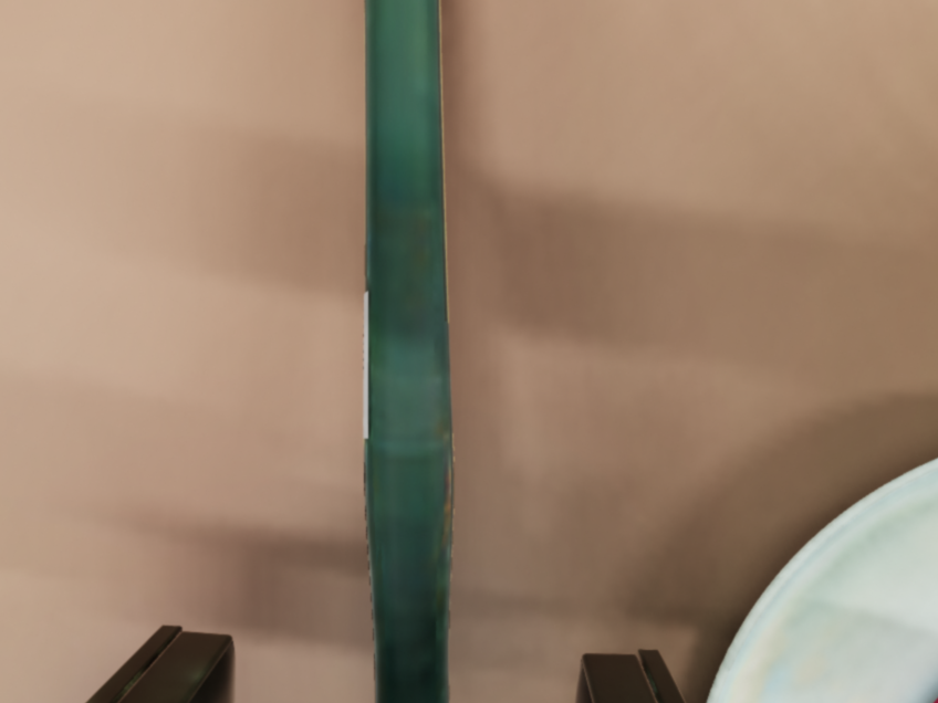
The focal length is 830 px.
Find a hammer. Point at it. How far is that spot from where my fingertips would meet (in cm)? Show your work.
Where the fingertips would meet: pixel (412, 662), depth ~ 17.3 cm
Hammer: pixel (412, 198), depth ~ 16.1 cm
Forward = object depth - fingertip depth = 16.1 - 17.3 = -1.2 cm
Right of the fingertips ~ 0.1 cm
Down from the fingertips ~ -9.4 cm
Distance = sqrt(forward**2 + right**2 + down**2) = sqrt((-1.2)**2 + 0.1**2 + (-9.4)**2) = 9.5 cm
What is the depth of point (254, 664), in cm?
21.5
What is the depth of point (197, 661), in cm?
14.9
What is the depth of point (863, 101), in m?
0.205
